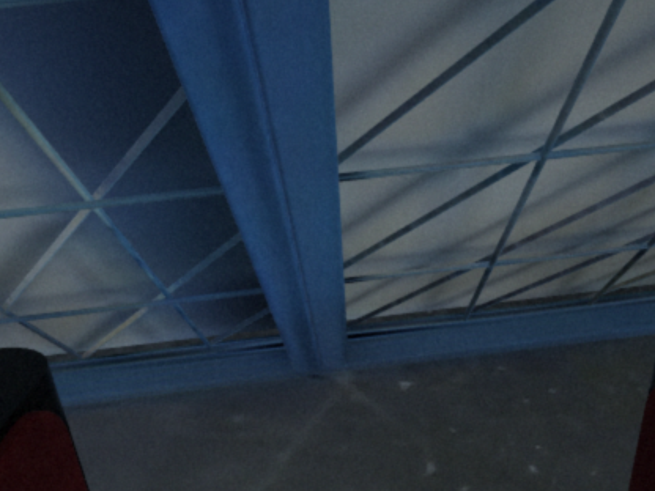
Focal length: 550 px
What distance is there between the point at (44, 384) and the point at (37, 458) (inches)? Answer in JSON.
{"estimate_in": 0.5}

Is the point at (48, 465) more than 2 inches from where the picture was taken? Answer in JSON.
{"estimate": true}

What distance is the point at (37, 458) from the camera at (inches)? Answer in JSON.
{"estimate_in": 3.2}

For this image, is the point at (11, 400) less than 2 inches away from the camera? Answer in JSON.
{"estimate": false}

